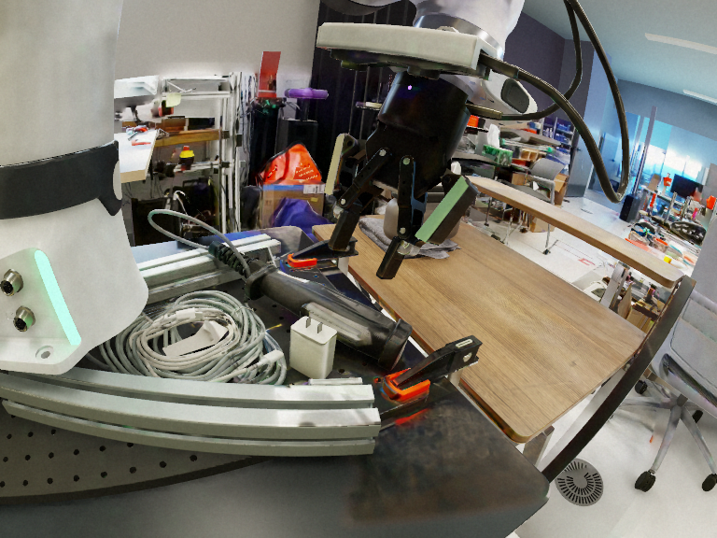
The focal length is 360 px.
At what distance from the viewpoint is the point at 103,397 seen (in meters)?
0.204

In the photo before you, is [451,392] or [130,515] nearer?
[130,515]

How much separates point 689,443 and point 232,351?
194.3cm

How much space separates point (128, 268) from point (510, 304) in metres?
0.569

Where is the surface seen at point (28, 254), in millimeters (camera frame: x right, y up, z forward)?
(-218, 10, 164)

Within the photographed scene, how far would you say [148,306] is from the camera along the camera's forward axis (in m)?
0.375

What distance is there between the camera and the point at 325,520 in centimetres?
20.7

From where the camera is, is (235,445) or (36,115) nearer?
(36,115)

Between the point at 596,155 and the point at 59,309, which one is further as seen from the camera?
the point at 59,309

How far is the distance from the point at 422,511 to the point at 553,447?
1.206m

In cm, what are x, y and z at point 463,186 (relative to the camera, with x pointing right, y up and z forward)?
(7.8, 6.1, 25.2)

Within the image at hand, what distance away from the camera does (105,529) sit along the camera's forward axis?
160 millimetres

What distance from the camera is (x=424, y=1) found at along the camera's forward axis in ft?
0.786

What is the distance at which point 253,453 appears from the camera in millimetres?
230

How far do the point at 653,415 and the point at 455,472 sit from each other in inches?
67.62

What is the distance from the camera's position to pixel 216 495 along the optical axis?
21.1 centimetres

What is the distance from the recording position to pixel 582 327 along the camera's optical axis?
0.539 metres
